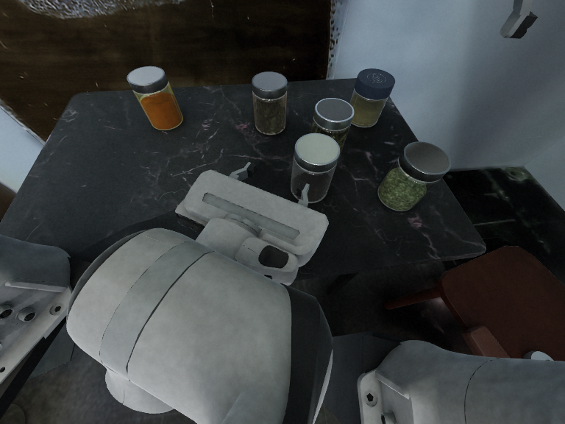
The camera is separated from point [11, 333] by 288 millimeters.
The front-to-back separation from point [274, 315] back to the large glass jar at [265, 115] is 380 millimeters.
In this image, the depth of point [32, 309] is roughly 301 millimeters.
Out of point [520, 233] and point [452, 414], the one further from the camera is point [520, 233].
Point [563, 368] is at a depth of 141 millimeters.
The distance from the camera to point [367, 280] is 1097 millimeters.
